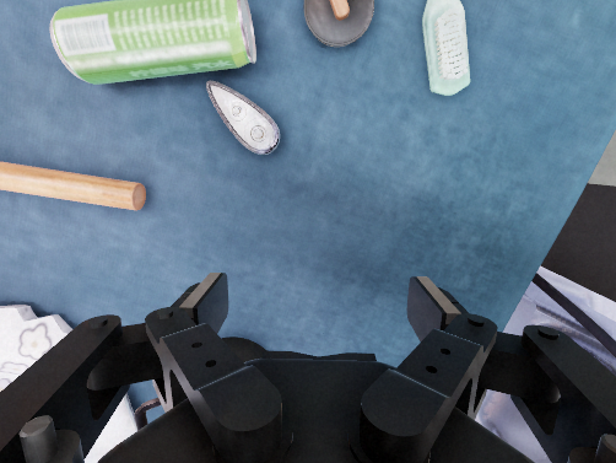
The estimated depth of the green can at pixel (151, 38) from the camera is 230 millimetres.
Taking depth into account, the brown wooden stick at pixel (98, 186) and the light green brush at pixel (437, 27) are 329 millimetres apart.
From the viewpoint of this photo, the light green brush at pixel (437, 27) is 261 millimetres away.
